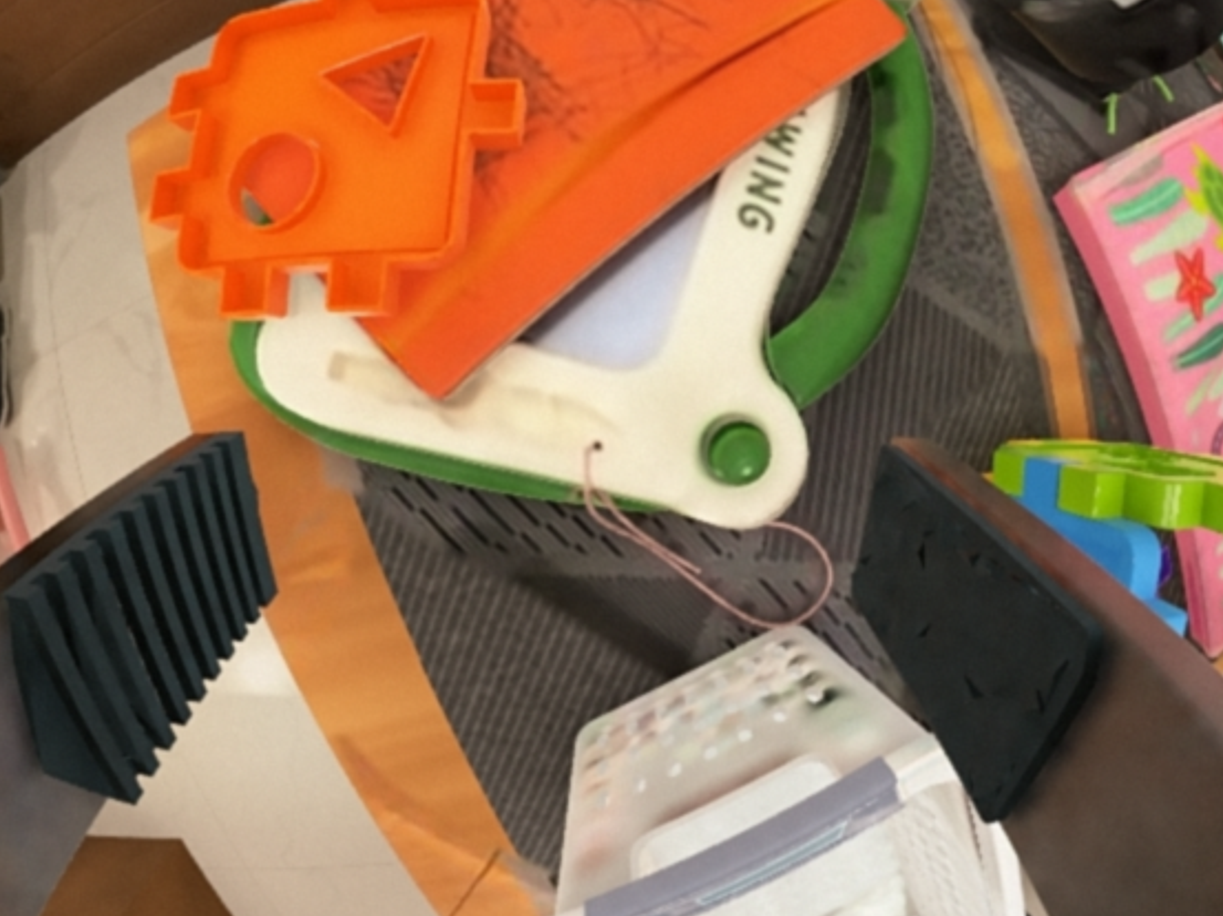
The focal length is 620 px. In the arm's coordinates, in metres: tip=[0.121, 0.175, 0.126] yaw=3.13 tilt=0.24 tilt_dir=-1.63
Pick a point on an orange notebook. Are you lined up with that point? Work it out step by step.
Orange notebook: at (635, 91)
Spot straight below the gripper: (568, 439)
Gap right in the picture ≈ 0.019 m
Gap up in the picture ≈ 0.109 m
Picture right, in the arm's axes = (cos(yaw), sin(yaw)) = (cos(3.13), sin(3.13)) = (-1.000, 0.012)
Picture up, in the arm's axes = (-sin(yaw), cos(yaw)) = (-0.012, -1.000)
Move = gap right * picture right + gap up * picture up = 0.019 * (-1.000, 0.012) + 0.109 * (-0.012, -1.000) = (-0.020, -0.109) m
New position = tip + move = (0.121, 0.175) + (-0.020, -0.109) = (0.101, 0.066) m
Length of the move = sqrt((-0.020)^2 + (-0.109)^2) = 0.111 m
Lined up (within 0.02 m)? 0.111 >= 0.02, so no
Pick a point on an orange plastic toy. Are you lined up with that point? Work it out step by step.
Orange plastic toy: at (399, 178)
Spot straight below the gripper: (568, 439)
Gap right in the picture ≈ -0.052 m
Gap up in the picture ≈ 0.080 m
Picture right, in the arm's axes = (cos(yaw), sin(yaw)) = (cos(3.13), sin(3.13)) = (-1.000, 0.012)
Picture up, in the arm's axes = (-sin(yaw), cos(yaw)) = (-0.012, -1.000)
Move = gap right * picture right + gap up * picture up = -0.052 * (-1.000, 0.012) + 0.080 * (-0.012, -1.000) = (0.051, -0.081) m
New position = tip + move = (0.121, 0.175) + (0.051, -0.081) = (0.172, 0.094) m
Length of the move = sqrt(0.051^2 + (-0.081)^2) = 0.096 m
Lined up (within 0.02 m)? 0.096 >= 0.02, so no
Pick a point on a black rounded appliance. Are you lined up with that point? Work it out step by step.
Black rounded appliance: at (1069, 18)
Spot straight below the gripper: (568, 439)
Gap right in the picture ≈ 0.187 m
Gap up in the picture ≈ 0.179 m
Picture right, in the arm's axes = (cos(yaw), sin(yaw)) = (cos(3.13), sin(3.13)) = (-1.000, 0.012)
Picture up, in the arm's axes = (-sin(yaw), cos(yaw)) = (-0.012, -1.000)
Move = gap right * picture right + gap up * picture up = 0.187 * (-1.000, 0.012) + 0.179 * (-0.012, -1.000) = (-0.189, -0.177) m
New position = tip + move = (0.121, 0.175) + (-0.189, -0.177) = (-0.068, -0.002) m
Length of the move = sqrt((-0.189)^2 + (-0.177)^2) = 0.259 m
Lined up (within 0.02 m)? 0.259 >= 0.02, so no
